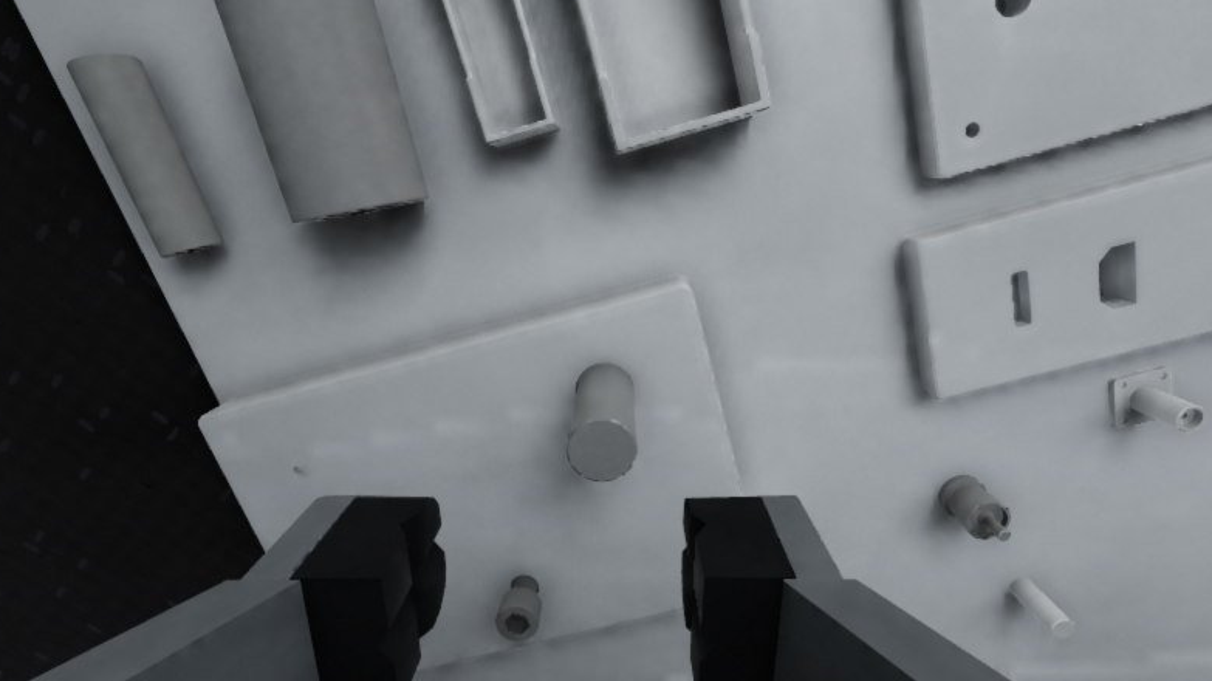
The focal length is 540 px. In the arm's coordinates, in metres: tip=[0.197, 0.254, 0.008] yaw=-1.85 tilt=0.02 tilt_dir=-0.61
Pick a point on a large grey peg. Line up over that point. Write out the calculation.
Large grey peg: pixel (595, 455)
Spot straight below the gripper: (591, 353)
Gap right in the picture ~ 0.002 m
Gap up in the picture ~ -0.012 m
Picture right, in the arm's axes = (cos(yaw), sin(yaw)) = (cos(-1.85), sin(-1.85)) = (-0.276, -0.961)
Picture up, in the arm's axes = (-sin(yaw), cos(yaw)) = (0.961, -0.276)
Move = gap right * picture right + gap up * picture up = 0.002 * (-0.276, -0.961) + (-0.012) * (0.961, -0.276) = (-0.012, 0.001) m
Goal = tip + move = (0.197, 0.254) + (-0.012, 0.001) = (0.185, 0.255) m
Distance to move = sqrt((-0.012)**2 + 0.001**2) = 0.012 m
Lined up before the move (within 0.02 m)? 0.012 < 0.02, so yes
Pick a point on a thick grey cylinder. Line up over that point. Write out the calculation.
Thick grey cylinder: pixel (332, 79)
Spot straight below the gripper: (591, 353)
Gap right in the picture ~ -0.055 m
Gap up in the picture ~ 0.069 m
Picture right, in the arm's axes = (cos(yaw), sin(yaw)) = (cos(-1.85), sin(-1.85)) = (-0.276, -0.961)
Picture up, in the arm's axes = (-sin(yaw), cos(yaw)) = (0.961, -0.276)
Move = gap right * picture right + gap up * picture up = -0.055 * (-0.276, -0.961) + 0.069 * (0.961, -0.276) = (0.081, 0.034) m
Goal = tip + move = (0.197, 0.254) + (0.081, 0.034) = (0.278, 0.288) m
Distance to move = sqrt(0.081**2 + 0.034**2) = 0.088 m
Lined up before the move (within 0.02 m)? 0.088 >= 0.02, so no
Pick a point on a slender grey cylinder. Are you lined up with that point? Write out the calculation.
Slender grey cylinder: pixel (161, 211)
Spot straight below the gripper: (591, 353)
Gap right in the picture ~ -0.112 m
Gap up in the picture ~ 0.040 m
Picture right, in the arm's axes = (cos(yaw), sin(yaw)) = (cos(-1.85), sin(-1.85)) = (-0.276, -0.961)
Picture up, in the arm's axes = (-sin(yaw), cos(yaw)) = (0.961, -0.276)
Move = gap right * picture right + gap up * picture up = -0.112 * (-0.276, -0.961) + 0.040 * (0.961, -0.276) = (0.069, 0.097) m
Goal = tip + move = (0.197, 0.254) + (0.069, 0.097) = (0.266, 0.351) m
Distance to move = sqrt(0.069**2 + 0.097**2) = 0.119 m
Lined up (within 0.02 m)? 0.119 >= 0.02, so no
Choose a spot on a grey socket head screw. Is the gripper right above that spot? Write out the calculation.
Grey socket head screw: pixel (519, 619)
Spot straight below the gripper: (591, 353)
Gap right in the picture ~ -0.022 m
Gap up in the picture ~ -0.082 m
Picture right, in the arm's axes = (cos(yaw), sin(yaw)) = (cos(-1.85), sin(-1.85)) = (-0.276, -0.961)
Picture up, in the arm's axes = (-sin(yaw), cos(yaw)) = (0.961, -0.276)
Move = gap right * picture right + gap up * picture up = -0.022 * (-0.276, -0.961) + (-0.082) * (0.961, -0.276) = (-0.073, 0.044) m
Goal = tip + move = (0.197, 0.254) + (-0.073, 0.044) = (0.124, 0.298) m
Distance to move = sqrt((-0.073)**2 + 0.044**2) = 0.085 m
Lined up (within 0.02 m)? 0.085 >= 0.02, so no
